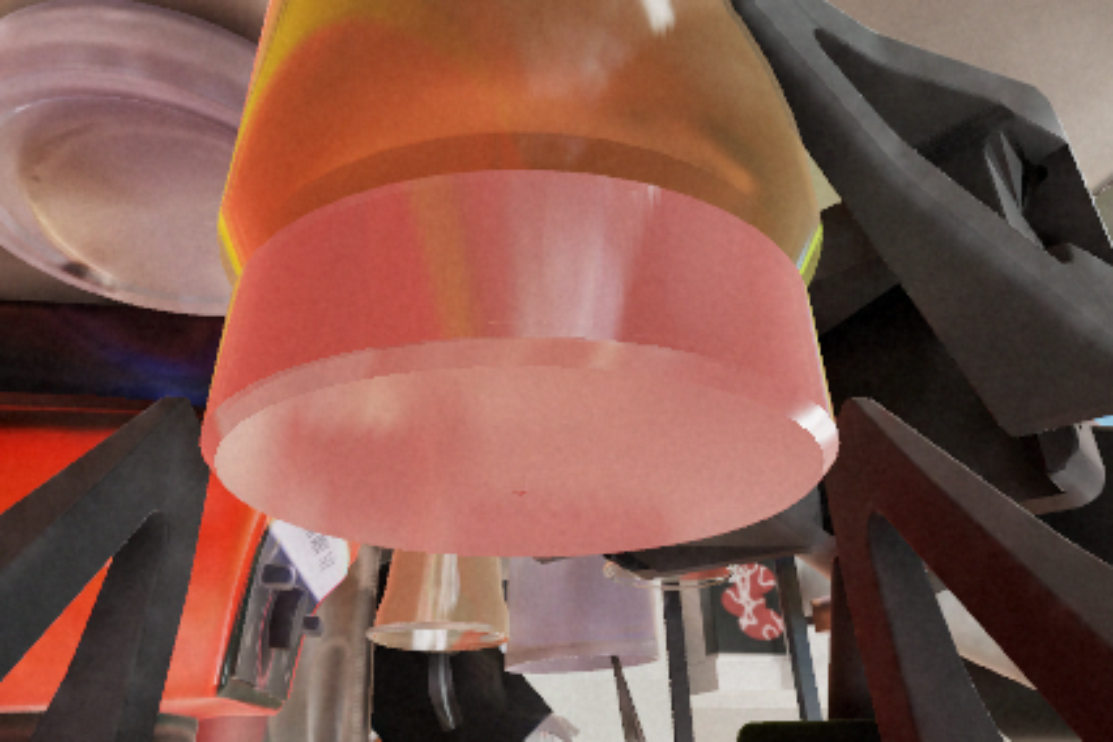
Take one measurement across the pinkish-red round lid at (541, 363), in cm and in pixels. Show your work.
True span ~ 6.5 cm
Edges: (217, 363), (822, 363)
Span in pixels = 822 - 217 = 605 px
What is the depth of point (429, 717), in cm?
67.5
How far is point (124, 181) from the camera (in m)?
0.239
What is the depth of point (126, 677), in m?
0.090
